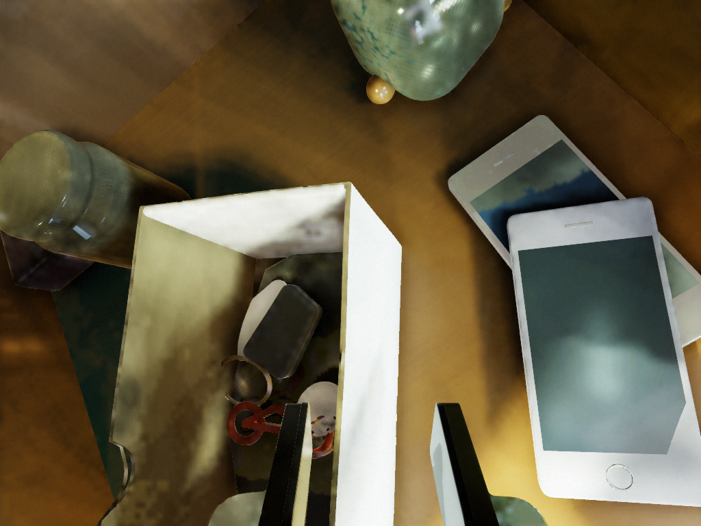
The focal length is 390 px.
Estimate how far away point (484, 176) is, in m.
0.178
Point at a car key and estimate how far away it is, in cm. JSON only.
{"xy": [281, 332], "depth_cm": 17.9}
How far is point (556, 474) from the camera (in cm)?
14.2
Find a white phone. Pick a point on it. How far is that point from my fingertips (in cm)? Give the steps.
Where the fingertips would meet: at (370, 421), depth ≈ 11.9 cm
White phone: at (569, 316), depth ≈ 15.0 cm
Forward = object depth - fingertip depth = 15.0 - 11.9 = 3.1 cm
Right of the fingertips ≈ 7.9 cm
Down from the fingertips ≈ -2.8 cm
Straight-line distance = sqrt(forward^2 + right^2 + down^2) = sqrt(3.1^2 + 7.9^2 + (-2.8)^2) = 8.9 cm
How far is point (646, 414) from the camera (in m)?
0.136
